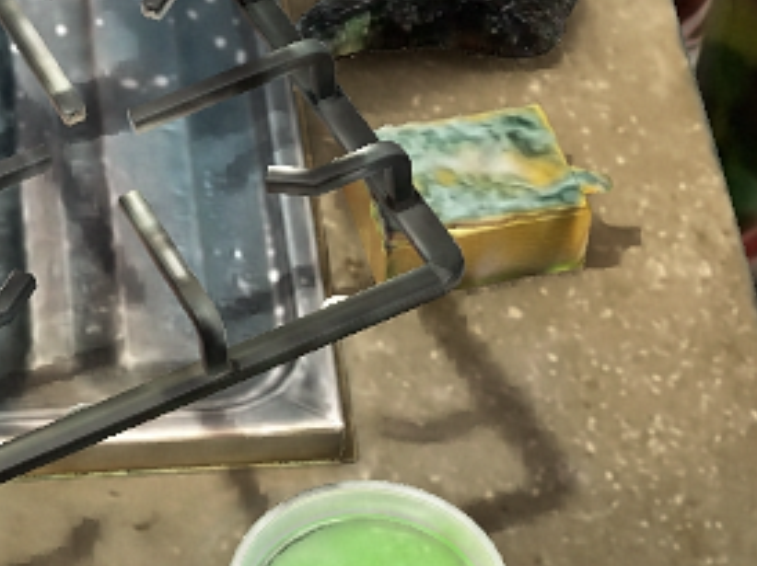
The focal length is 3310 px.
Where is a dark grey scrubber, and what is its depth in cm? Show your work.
Pixel: (355, 20)
Opposite edges: (318, 2), (577, 2)
Span in the image = 577 - 318 = 259 px
True span ≈ 13.2 cm
Distance = focal length · true span / span in the image = 3310 · 13.2 / 259 = 168.7 cm
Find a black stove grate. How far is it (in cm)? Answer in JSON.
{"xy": [305, 56], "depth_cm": 144.2}
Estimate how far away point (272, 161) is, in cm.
157.9
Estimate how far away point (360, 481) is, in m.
1.400
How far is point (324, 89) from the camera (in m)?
1.460
